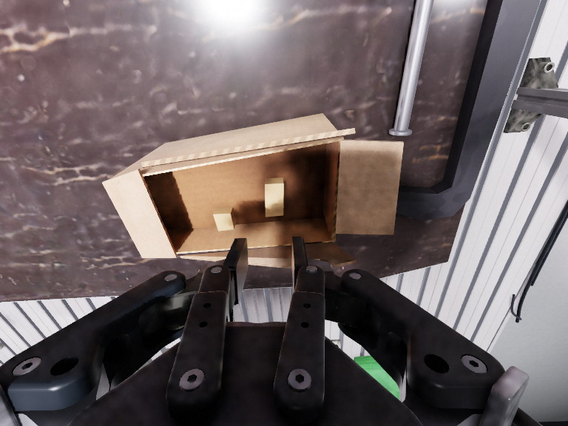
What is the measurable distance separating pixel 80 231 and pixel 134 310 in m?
0.373

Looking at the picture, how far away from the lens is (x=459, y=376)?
0.211 feet

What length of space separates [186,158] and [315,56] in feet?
0.634

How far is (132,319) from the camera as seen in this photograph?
91 millimetres

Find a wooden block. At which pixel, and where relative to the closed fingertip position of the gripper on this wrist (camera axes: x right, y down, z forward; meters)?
(274,208), offset (-0.001, -0.029, 0.088)

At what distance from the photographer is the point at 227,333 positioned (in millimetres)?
82

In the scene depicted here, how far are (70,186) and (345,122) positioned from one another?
1.192 ft

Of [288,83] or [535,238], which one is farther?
[535,238]

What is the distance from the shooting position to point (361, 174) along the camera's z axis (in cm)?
20.0

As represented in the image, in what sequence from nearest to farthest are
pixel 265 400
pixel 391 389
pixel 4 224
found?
pixel 265 400
pixel 4 224
pixel 391 389

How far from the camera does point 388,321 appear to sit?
90mm

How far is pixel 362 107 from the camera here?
11.49 inches

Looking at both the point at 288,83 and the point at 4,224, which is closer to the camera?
the point at 288,83

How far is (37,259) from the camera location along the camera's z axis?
40.0 cm

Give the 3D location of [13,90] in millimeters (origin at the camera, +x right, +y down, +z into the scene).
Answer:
(-297, -135, 282)

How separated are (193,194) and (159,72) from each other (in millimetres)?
138

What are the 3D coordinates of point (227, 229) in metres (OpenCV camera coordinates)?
(-0.058, 0.017, 0.262)

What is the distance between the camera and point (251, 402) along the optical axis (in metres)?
0.061
